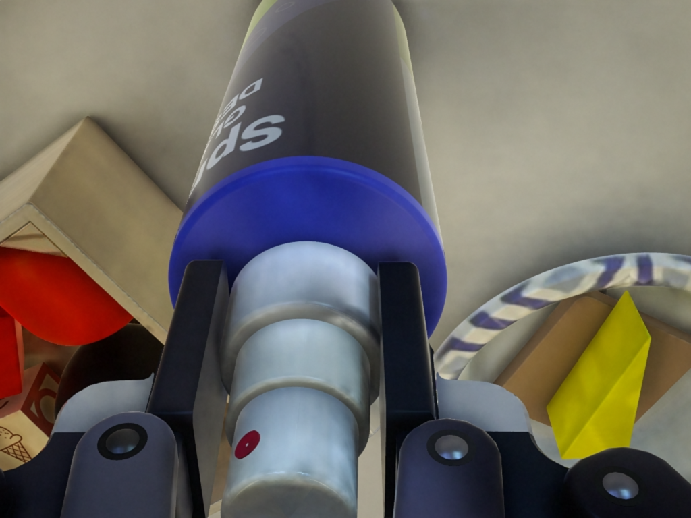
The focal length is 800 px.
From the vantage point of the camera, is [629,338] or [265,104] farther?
[629,338]

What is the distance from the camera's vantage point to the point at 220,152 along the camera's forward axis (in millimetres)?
149

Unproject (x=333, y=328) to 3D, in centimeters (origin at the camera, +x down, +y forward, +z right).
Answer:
(1.0, 12.1, -0.2)

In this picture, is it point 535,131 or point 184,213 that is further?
point 535,131

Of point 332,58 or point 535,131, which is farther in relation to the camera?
point 535,131

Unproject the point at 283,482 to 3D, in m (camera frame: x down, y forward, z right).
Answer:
(0.027, 0.098, -0.008)

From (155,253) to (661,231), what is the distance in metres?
0.19

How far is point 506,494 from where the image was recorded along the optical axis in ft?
0.31

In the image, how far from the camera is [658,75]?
26.8 cm

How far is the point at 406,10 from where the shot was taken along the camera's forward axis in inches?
10.09

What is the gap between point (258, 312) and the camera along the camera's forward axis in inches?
4.75

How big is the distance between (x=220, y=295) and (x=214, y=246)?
12 mm

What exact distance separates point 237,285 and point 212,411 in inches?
0.91

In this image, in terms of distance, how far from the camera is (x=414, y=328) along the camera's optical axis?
117mm

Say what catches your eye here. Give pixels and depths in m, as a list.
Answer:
- small yellow block (614, 380): 0.293 m

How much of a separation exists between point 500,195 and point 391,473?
199 mm

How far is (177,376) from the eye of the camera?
0.11 metres

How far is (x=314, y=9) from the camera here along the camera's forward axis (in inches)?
8.02
